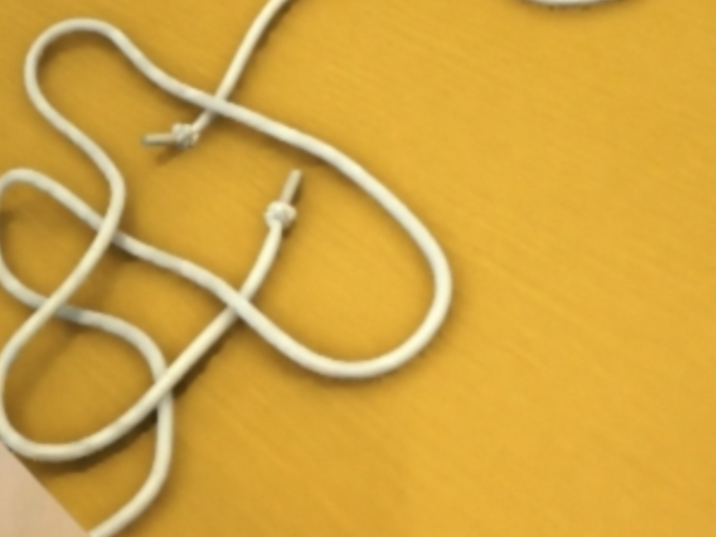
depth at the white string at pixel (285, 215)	47cm
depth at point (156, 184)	51cm
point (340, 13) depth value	54cm
